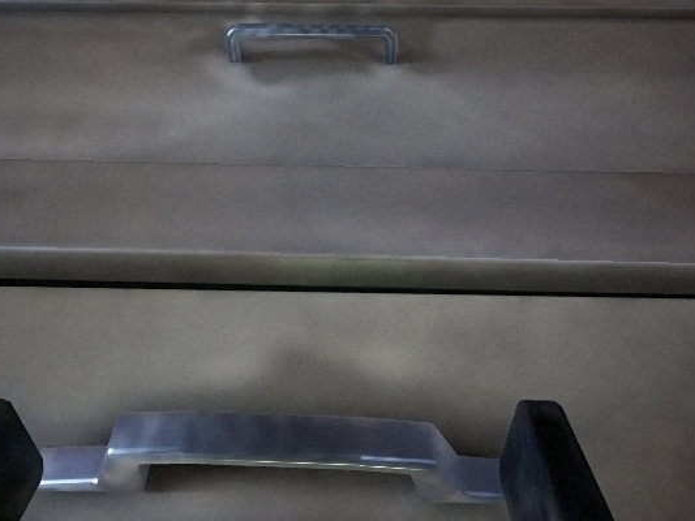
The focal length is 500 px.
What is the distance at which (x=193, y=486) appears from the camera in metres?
0.13

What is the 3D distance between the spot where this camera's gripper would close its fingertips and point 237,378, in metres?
0.05

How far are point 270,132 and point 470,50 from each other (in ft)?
0.49

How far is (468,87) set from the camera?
0.935 ft

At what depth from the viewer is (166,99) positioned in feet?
0.89

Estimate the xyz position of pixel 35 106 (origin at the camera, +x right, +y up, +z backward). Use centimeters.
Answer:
(-16.9, 8.4, -26.6)

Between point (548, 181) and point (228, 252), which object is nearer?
point (228, 252)

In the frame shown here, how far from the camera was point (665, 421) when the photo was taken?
5.53 inches

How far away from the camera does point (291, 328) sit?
160 mm

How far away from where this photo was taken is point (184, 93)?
277 mm

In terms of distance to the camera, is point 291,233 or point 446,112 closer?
point 291,233

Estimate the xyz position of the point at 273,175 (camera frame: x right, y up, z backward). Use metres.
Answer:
(-0.032, 0.037, -0.216)

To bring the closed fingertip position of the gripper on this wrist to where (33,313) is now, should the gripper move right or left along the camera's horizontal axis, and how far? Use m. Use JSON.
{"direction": "left", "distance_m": 0.089}

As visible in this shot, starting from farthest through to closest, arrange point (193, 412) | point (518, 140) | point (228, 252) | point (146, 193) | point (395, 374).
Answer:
point (518, 140) > point (146, 193) > point (228, 252) > point (395, 374) > point (193, 412)

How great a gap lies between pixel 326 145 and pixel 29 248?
0.14 m

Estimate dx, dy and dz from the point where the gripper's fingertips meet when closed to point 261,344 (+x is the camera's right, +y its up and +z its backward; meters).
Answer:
(-0.012, -0.003, -0.056)

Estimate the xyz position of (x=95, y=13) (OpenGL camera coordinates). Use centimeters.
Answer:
(-17.9, 17.6, -35.0)

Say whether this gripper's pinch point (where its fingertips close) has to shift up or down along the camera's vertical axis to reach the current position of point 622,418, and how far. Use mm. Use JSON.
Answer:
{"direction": "down", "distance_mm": 21}

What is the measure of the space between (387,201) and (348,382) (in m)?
0.09

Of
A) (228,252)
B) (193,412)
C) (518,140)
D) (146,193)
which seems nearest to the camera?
(193,412)

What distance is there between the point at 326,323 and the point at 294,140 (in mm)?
120

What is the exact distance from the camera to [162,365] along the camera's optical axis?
15.0 centimetres

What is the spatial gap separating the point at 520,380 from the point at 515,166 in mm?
122

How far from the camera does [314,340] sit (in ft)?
0.52

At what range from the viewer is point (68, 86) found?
28.0cm

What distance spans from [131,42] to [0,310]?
224mm

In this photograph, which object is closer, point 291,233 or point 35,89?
point 291,233
